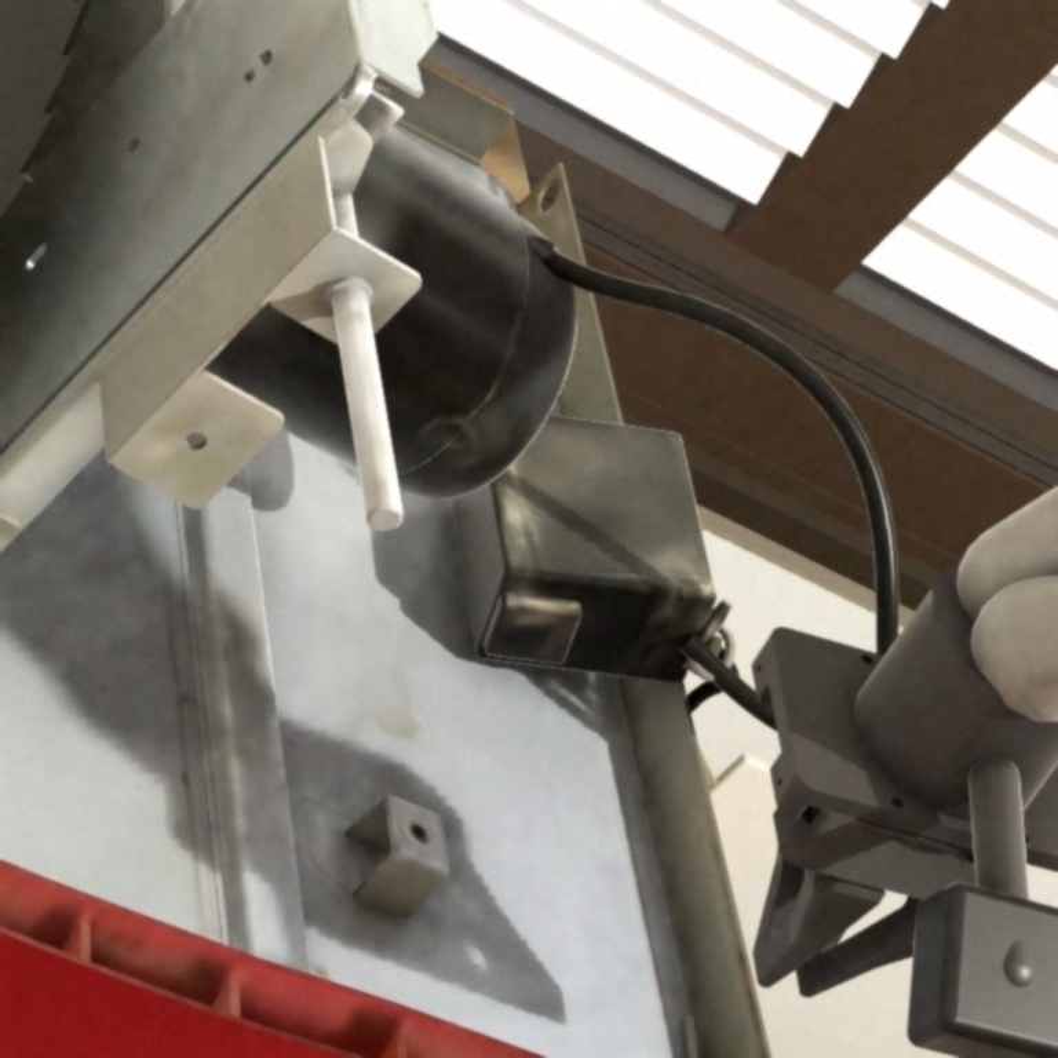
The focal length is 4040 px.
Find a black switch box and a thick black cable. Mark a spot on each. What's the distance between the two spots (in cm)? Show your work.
Black switch box: at (602, 522), depth ≈ 133.7 cm
Thick black cable: at (671, 303), depth ≈ 127.4 cm
Difference across the image ≈ 7.2 cm
Depth difference = 133.7 - 127.4 = 6.3 cm
Distance = √(difference across the image² + depth difference²) = √(7.2² + 6.3²) = 9.6 cm
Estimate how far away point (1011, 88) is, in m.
2.397
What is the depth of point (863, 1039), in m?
2.859
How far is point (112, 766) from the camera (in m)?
1.171
